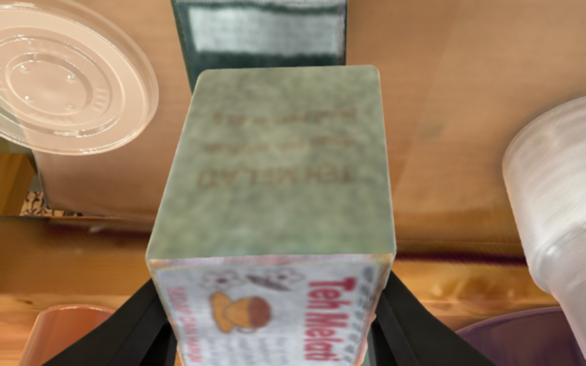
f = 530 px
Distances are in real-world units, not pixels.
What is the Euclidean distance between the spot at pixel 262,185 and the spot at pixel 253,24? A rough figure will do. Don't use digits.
two inches
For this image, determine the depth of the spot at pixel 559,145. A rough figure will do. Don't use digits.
ten inches
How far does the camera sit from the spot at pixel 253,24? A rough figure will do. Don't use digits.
six inches
